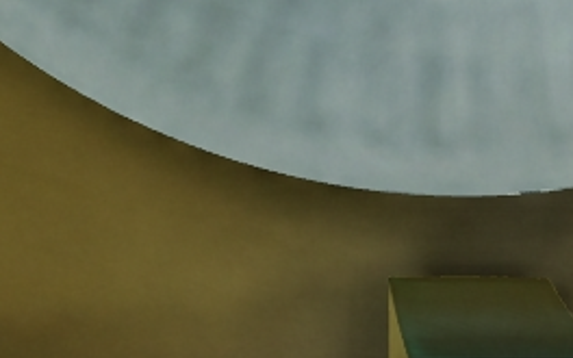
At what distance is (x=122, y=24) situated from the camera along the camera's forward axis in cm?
15.9

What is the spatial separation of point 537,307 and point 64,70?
0.263ft

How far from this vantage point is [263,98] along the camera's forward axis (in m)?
0.161

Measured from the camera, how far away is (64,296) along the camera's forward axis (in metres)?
0.186

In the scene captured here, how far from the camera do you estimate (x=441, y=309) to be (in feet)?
0.527

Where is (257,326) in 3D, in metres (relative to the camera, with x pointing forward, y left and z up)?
(0.187, 0.005, -0.026)

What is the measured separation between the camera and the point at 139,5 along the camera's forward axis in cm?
15.9

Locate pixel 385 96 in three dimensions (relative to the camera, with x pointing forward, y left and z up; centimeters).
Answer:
(16.2, -1.5, 1.3)

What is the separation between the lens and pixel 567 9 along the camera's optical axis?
0.539 ft

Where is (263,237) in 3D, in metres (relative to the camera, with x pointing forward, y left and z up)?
(0.184, 0.004, -0.010)

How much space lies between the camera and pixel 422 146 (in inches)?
6.33

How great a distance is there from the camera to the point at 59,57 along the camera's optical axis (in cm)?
15.8

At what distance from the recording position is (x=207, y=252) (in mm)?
184
